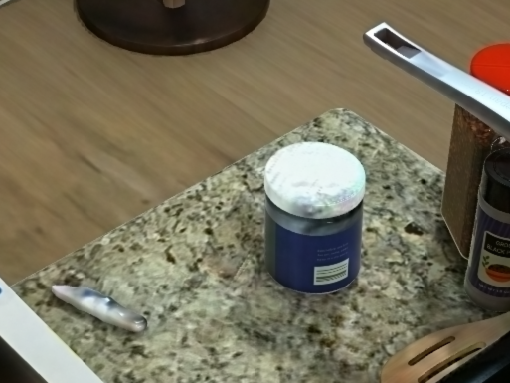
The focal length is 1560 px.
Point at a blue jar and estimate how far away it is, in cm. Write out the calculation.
Position in the image: (292, 256)
Endpoints: (264, 242), (360, 247)
Span in pixels = √((360 - 264)² + (247 - 242)²) = 96 px
Physical span ≈ 6.5 cm
Depth = focal length · physical span / span in pixels = 1560 · 6.5 / 96 = 105.6 cm
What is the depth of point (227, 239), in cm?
110.6
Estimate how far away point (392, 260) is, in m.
1.087
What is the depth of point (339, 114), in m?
1.215
